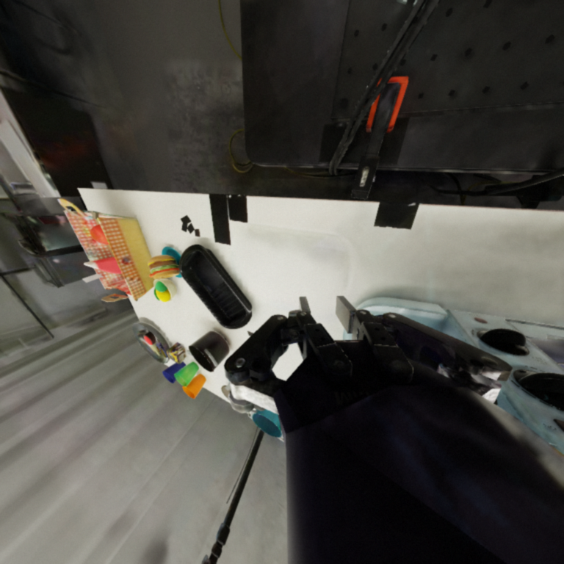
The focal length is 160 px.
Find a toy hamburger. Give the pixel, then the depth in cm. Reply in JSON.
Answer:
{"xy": [161, 264], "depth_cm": 45.2}

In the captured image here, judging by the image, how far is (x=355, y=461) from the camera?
0.035m

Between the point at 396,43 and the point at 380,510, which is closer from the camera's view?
the point at 380,510

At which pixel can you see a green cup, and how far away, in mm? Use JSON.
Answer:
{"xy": [193, 368], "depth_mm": 751}

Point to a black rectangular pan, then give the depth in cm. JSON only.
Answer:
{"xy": [214, 295], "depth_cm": 50.1}

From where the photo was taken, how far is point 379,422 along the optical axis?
0.127 feet

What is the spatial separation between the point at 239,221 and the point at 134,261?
1.296ft

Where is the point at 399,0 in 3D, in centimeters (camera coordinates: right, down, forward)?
(10.7, -25.6, 14.9)

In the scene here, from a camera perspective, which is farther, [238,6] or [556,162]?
[238,6]

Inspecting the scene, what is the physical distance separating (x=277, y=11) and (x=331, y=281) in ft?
1.185

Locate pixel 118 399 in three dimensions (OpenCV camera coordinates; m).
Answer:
(-1.066, 0.764, 1.066)

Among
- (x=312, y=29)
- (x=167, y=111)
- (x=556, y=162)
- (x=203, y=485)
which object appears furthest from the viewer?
(x=167, y=111)

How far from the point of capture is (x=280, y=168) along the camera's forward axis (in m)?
0.979

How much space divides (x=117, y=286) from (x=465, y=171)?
0.881 m

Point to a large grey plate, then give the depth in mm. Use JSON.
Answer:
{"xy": [138, 327], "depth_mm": 854}

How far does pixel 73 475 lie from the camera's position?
30.16 inches

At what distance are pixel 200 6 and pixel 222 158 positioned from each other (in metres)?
0.628

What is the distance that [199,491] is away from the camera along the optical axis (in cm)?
74.1

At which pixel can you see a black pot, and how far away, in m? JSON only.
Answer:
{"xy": [211, 358], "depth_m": 0.482}

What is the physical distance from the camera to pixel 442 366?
0.087 m

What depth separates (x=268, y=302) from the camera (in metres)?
0.423

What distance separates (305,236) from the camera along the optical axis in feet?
1.023
